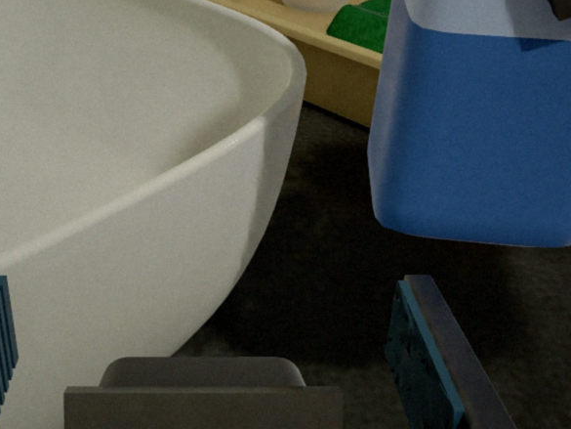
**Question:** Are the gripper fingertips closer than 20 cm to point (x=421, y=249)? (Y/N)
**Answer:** N.

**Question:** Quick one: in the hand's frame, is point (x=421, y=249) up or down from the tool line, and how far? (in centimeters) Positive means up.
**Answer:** -12.3

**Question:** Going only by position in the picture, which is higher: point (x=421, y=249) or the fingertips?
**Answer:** Point (x=421, y=249).

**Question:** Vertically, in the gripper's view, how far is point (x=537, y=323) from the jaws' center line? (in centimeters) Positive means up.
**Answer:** -13.0

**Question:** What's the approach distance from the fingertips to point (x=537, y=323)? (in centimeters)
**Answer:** 16.5

